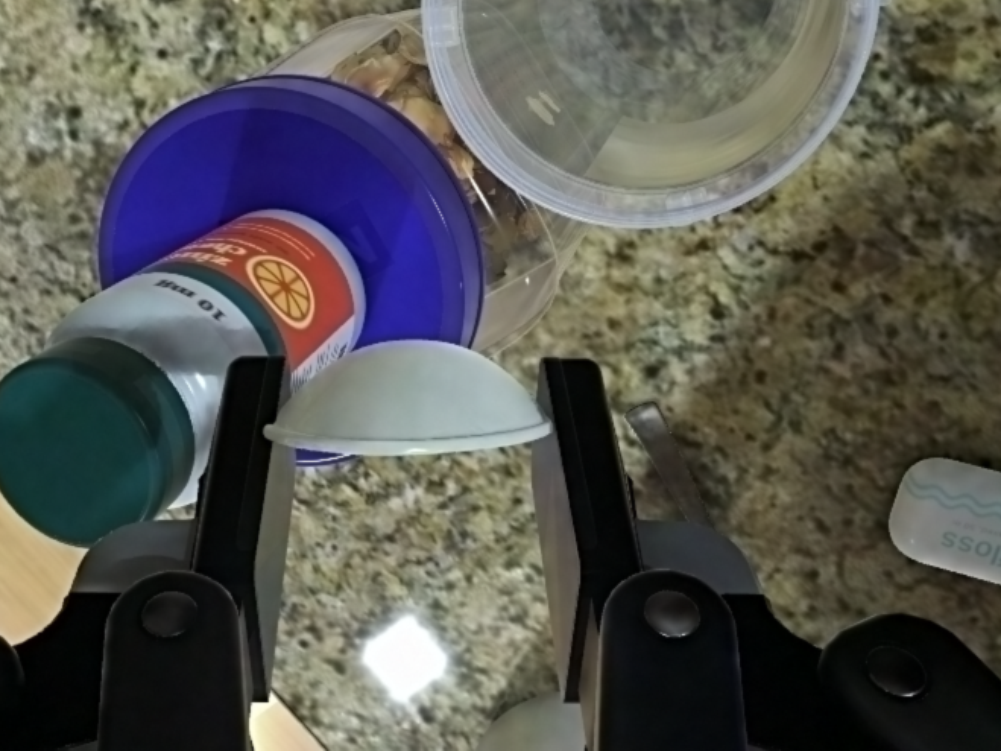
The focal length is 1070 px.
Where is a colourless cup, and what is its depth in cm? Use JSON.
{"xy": [723, 87], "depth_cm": 38.3}
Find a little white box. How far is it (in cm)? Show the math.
Location: (936, 532)
Opposite edges: (963, 574), (991, 469)
Size in the image = √((991 - 963)² + (574 - 469)²) = 109 px
Physical size ≈ 4.4 cm
Depth = focal length × physical size / size in the image = 1070 × 4.4 / 109 = 43.2 cm
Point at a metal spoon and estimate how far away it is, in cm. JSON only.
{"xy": [670, 465], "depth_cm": 46.4}
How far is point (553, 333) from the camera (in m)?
0.467
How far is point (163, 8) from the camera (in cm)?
47.8
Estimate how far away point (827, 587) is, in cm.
46.3
